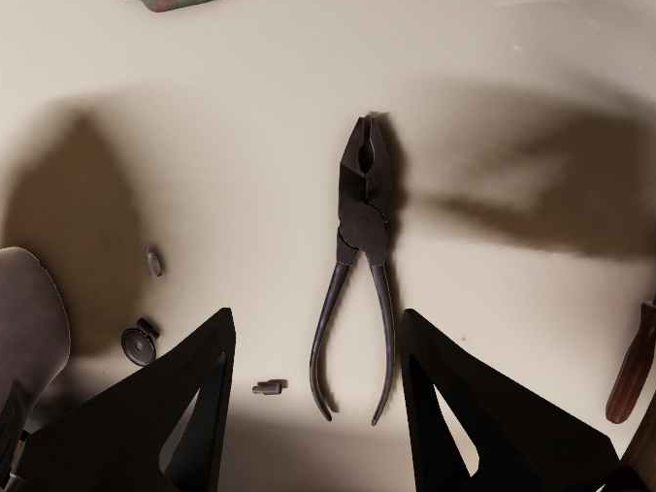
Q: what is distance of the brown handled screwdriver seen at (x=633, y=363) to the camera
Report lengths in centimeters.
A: Approx. 16.4 cm
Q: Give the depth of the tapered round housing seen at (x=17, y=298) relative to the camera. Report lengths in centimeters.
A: Approx. 17.5 cm
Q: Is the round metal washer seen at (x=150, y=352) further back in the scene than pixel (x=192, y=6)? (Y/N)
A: Y
